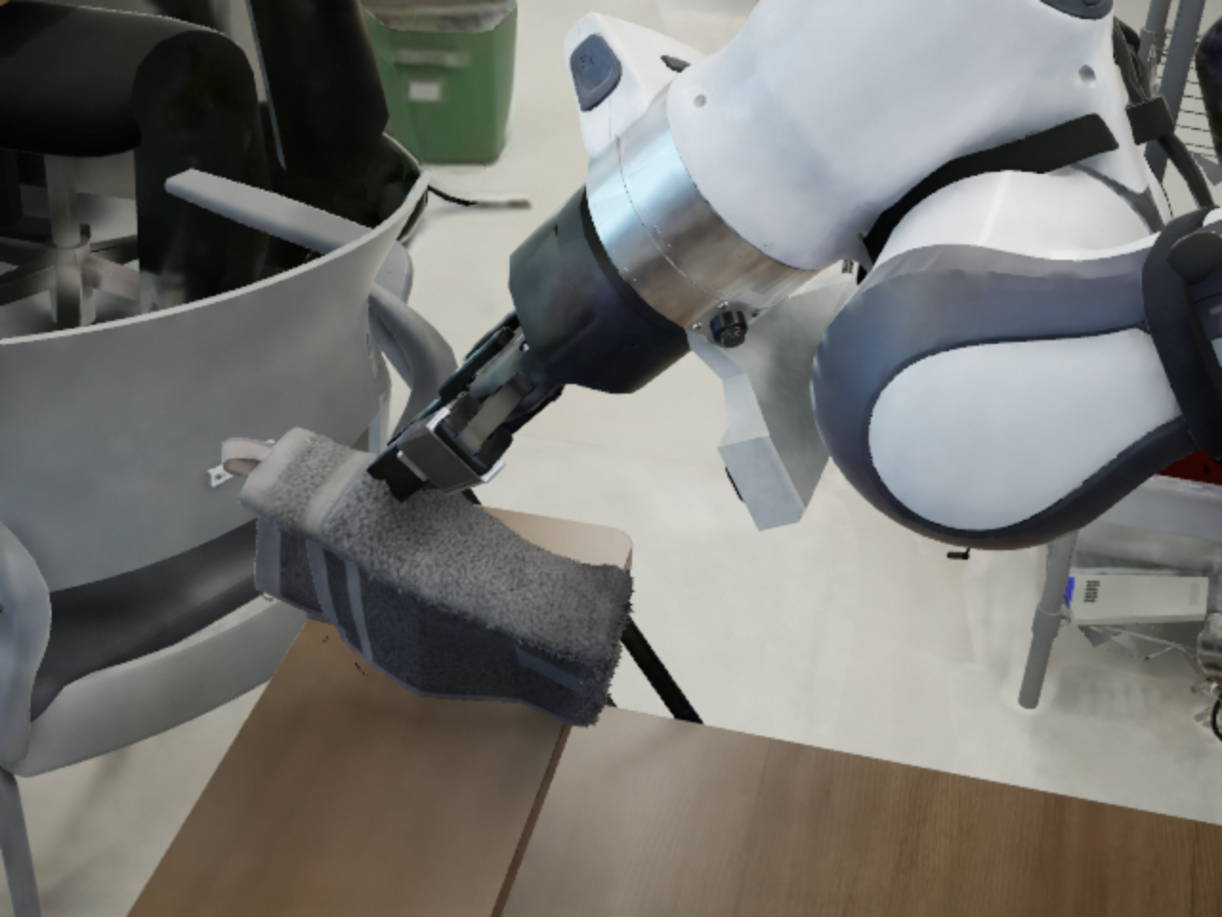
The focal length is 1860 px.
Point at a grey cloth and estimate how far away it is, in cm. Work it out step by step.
Pixel: (531, 616)
Edges: (239, 499), (612, 674)
Size in the image = √((612 − 239)² + (674 − 499)²) = 412 px
True size ≈ 18.0 cm
Distance from the camera = focal length × true size ÷ size in the image = 1860 × 18.0 ÷ 412 = 81.3 cm
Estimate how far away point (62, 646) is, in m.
1.505
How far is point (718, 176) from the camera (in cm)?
62.9
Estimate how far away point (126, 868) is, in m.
1.963
